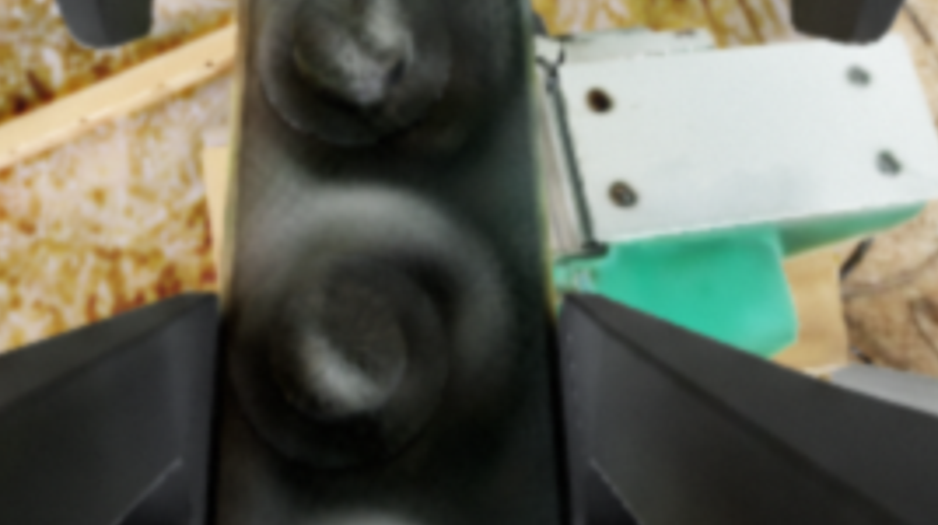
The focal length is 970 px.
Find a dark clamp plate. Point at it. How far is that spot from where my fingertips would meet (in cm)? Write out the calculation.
Where the fingertips would meet: pixel (391, 362), depth ≈ 8.0 cm
Dark clamp plate: pixel (421, 197), depth ≈ 7.8 cm
Ahead = object depth - fingertip depth = 7.8 - 8.0 = -0.2 cm
Right of the fingertips ≈ 0.2 cm
Down from the fingertips ≈ -1.4 cm
Distance = sqrt(ahead^2 + right^2 + down^2) = sqrt((-0.2)^2 + 0.2^2 + (-1.4)^2) = 1.4 cm
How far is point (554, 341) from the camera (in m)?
0.075
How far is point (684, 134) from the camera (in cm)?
38.0
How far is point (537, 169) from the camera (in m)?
0.079
